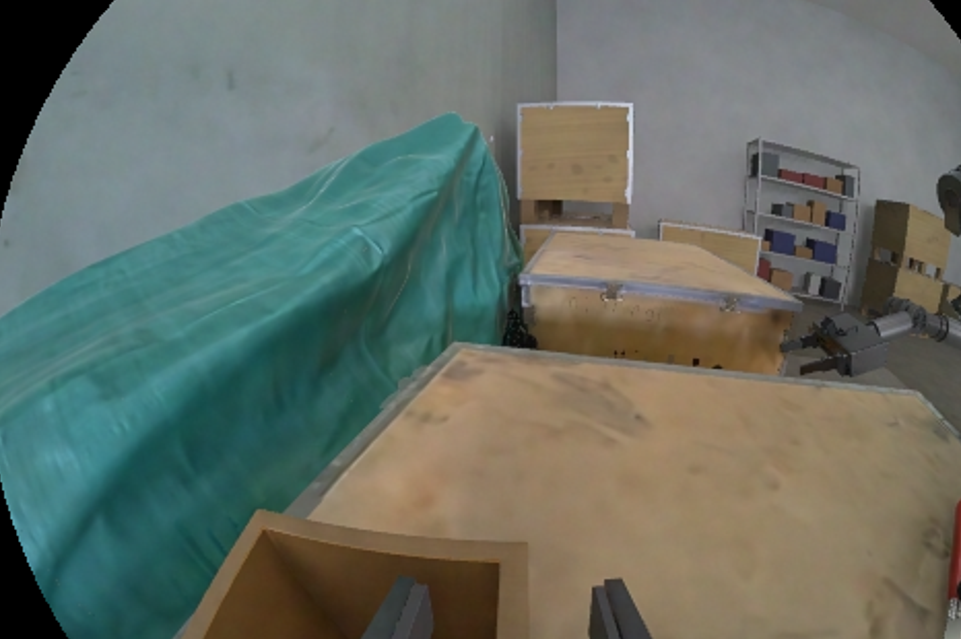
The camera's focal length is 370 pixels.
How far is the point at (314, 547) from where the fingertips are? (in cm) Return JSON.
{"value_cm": 5.4}

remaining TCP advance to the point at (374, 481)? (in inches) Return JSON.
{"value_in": 6.2}

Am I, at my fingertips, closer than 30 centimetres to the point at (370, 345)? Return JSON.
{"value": false}

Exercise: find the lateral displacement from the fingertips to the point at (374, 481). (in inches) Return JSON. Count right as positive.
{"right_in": -3.9}

